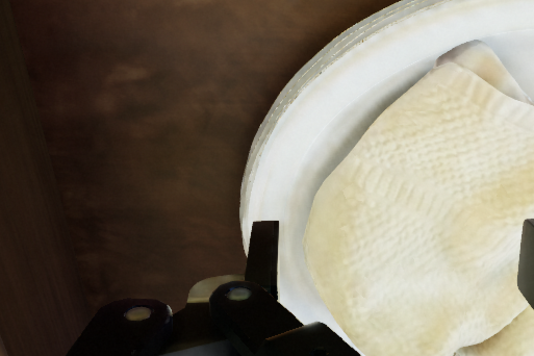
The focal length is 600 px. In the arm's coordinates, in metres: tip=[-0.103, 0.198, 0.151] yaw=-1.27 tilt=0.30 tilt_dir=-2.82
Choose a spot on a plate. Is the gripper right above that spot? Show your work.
Plate: at (252, 158)
Where the gripper would land: (356, 76)
Offset right in the image: about -0.048 m
Offset up in the image: about -0.052 m
Image right, in the arm's axes = (cos(yaw), sin(yaw)) = (cos(-1.27), sin(-1.27)) = (0.296, -0.955)
Image up, in the arm's axes = (-sin(yaw), cos(yaw)) = (0.955, 0.296)
Move = offset right * image right + offset up * image up = -0.048 * (0.296, -0.955) + (-0.052) * (0.955, 0.296) = (-0.064, 0.030) m
New position = tip + move = (-0.103, 0.198) + (-0.064, 0.030) = (-0.167, 0.228) m
Length of the move = sqrt((-0.064)^2 + 0.030^2) = 0.071 m
Lined up (within 0.02 m)? 0.071 >= 0.02, so no
